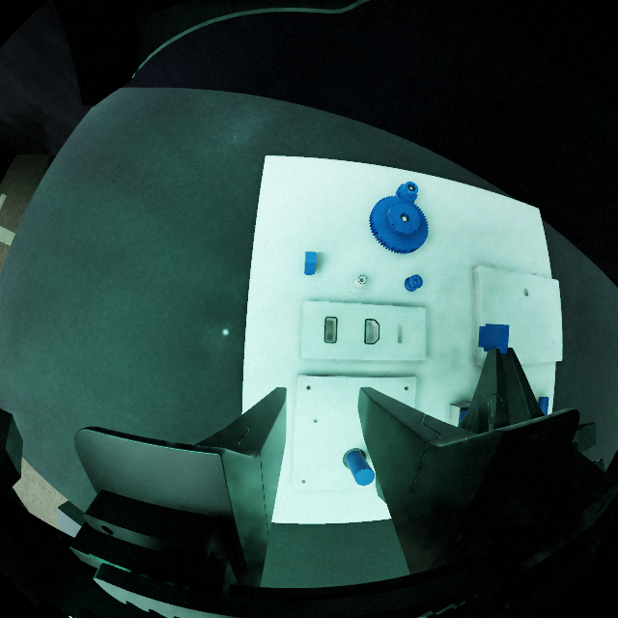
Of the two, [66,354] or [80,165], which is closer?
[66,354]

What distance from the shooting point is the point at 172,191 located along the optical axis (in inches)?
10.48

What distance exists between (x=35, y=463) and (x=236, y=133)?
1.705ft

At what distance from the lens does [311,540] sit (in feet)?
0.74

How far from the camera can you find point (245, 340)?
0.800 feet

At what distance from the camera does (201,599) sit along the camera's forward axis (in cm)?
1.8

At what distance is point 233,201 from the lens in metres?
0.27

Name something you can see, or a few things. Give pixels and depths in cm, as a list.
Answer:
- small blue block (499, 336): 16.8 cm
- large blue gear (404, 233): 24.6 cm
- blue cylinder (359, 474): 18.6 cm

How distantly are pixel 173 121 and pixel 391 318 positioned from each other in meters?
0.36

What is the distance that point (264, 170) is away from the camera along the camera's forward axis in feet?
0.88

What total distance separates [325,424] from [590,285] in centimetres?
47.2

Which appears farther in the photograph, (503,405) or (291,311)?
(291,311)

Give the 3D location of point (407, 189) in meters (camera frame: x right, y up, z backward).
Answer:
(0.100, 0.121, -0.252)

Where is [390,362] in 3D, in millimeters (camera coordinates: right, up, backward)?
(76, -50, -248)

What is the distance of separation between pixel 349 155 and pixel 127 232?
26.5 cm

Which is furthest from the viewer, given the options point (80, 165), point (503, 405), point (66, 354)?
point (80, 165)

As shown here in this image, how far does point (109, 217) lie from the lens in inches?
10.17

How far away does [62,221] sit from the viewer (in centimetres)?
25.4
